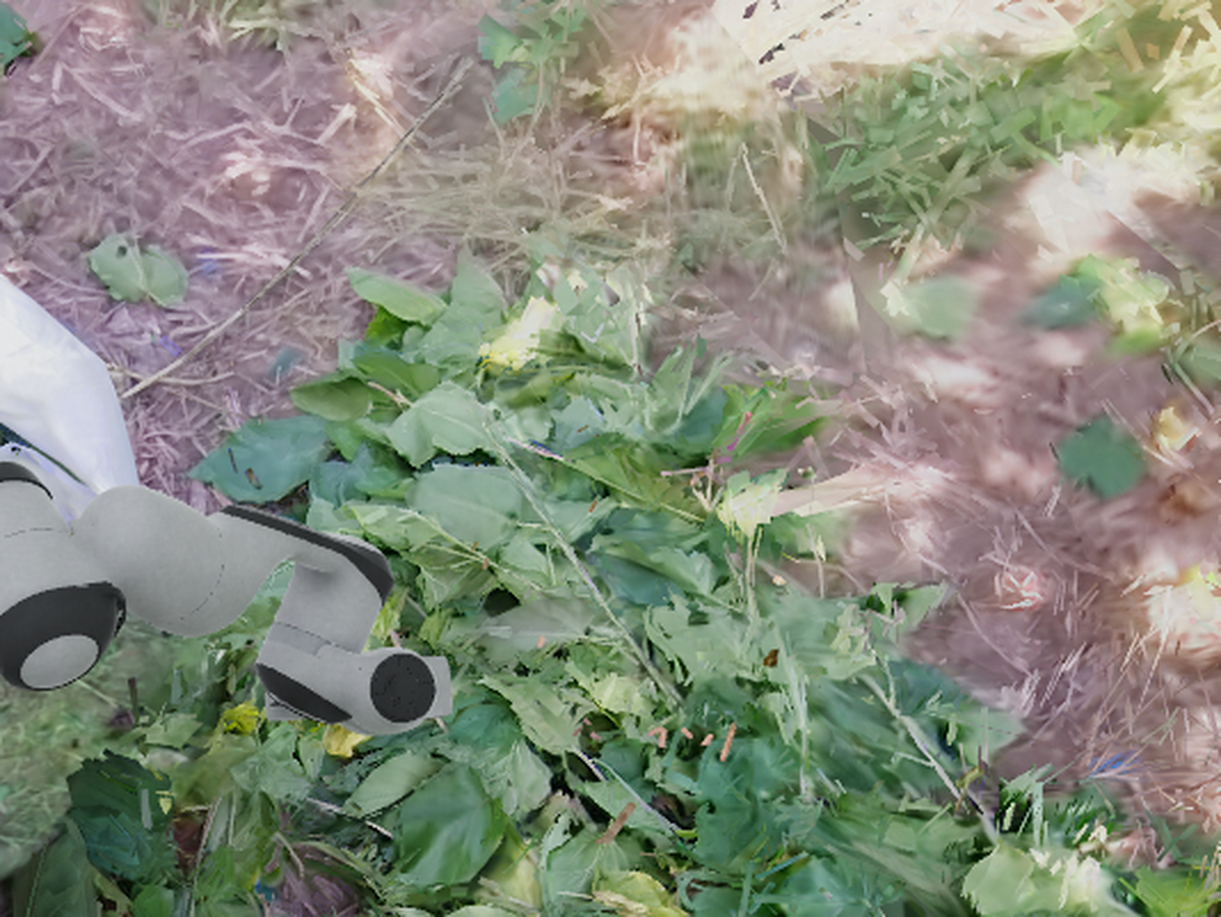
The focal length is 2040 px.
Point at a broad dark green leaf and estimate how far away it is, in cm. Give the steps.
Location: (442, 799)
Edge pixels: (404, 873), (489, 788)
Size in the image = √((489 − 404)² + (873 − 788)²) = 120 px
Physical size ≈ 12.7 cm
Distance = focal length × physical size / size in the image = 2040 × 12.7 / 120 = 215.9 cm
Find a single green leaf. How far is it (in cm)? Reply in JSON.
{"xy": [163, 286], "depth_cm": 283.5}
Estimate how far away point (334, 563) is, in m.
2.02
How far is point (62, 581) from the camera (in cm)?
169.9
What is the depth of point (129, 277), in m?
2.84
